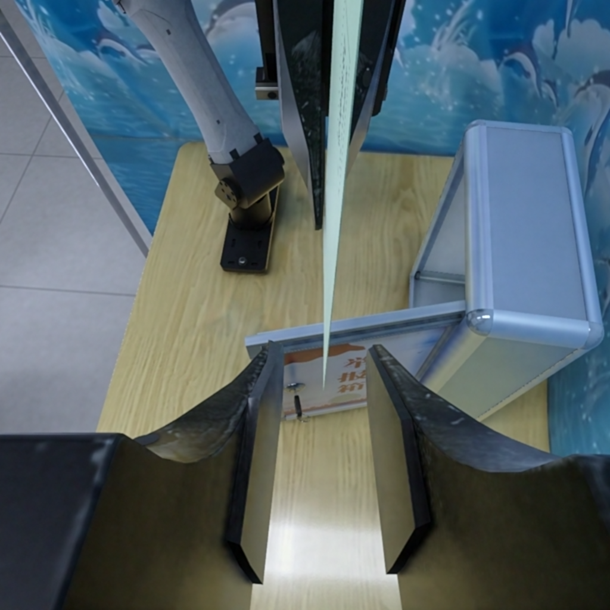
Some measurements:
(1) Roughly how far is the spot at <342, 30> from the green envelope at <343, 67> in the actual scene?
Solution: ~0.5 in
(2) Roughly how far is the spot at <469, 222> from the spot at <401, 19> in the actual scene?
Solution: ~7.1 in
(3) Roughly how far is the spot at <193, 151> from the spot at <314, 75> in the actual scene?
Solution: ~24.8 in
